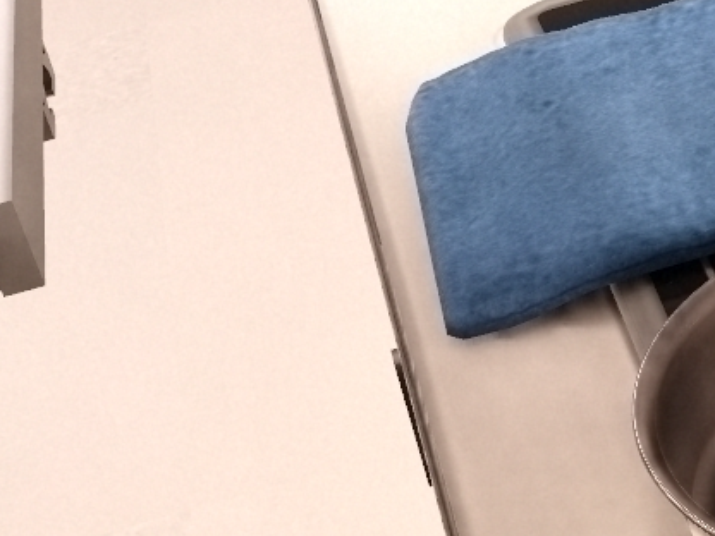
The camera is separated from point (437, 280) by 45.2 cm.
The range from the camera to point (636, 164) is 45.7 cm.
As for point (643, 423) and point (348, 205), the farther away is point (348, 205).
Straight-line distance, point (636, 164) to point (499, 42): 9.7 cm.
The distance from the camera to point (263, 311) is 145.1 cm.
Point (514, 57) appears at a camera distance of 51.2 cm.
